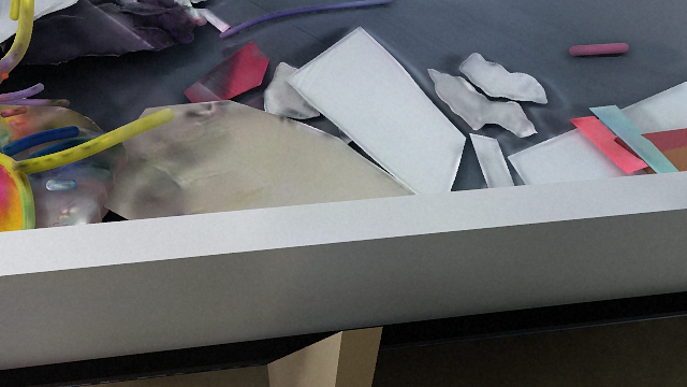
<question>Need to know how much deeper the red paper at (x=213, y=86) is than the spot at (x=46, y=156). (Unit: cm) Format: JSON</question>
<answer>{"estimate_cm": 12.4}</answer>
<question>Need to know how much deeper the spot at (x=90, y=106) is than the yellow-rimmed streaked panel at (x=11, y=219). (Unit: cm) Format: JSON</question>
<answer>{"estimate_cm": 11.7}</answer>
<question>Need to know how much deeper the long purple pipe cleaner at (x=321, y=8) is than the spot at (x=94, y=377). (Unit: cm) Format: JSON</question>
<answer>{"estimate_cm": 20.3}</answer>
